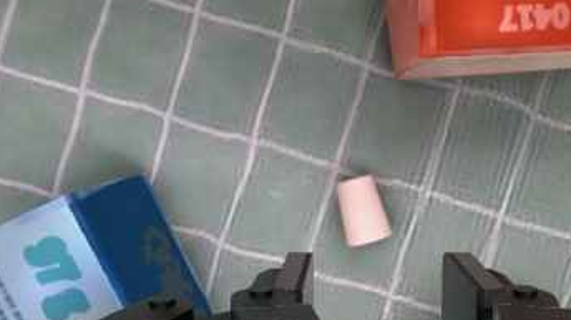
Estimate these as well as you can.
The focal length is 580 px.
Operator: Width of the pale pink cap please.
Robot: About 1.7 centimetres
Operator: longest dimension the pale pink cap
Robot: About 2.6 centimetres
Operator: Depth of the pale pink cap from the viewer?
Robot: About 24.1 centimetres
